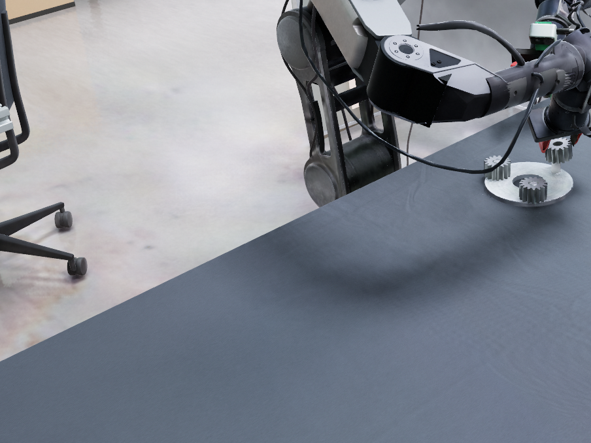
**Please tell me whether the point at (x=544, y=2) or the point at (x=367, y=232) is farther from the camera.**
The point at (x=544, y=2).

**Compute the depth of the round metal plate at (x=558, y=186) in camera coordinates. Answer in cm. Roughly is fine.**
About 142 cm.

**Which is more close to camera, the point at (x=505, y=31) or the grey gear at (x=561, y=151)?**
The grey gear at (x=561, y=151).

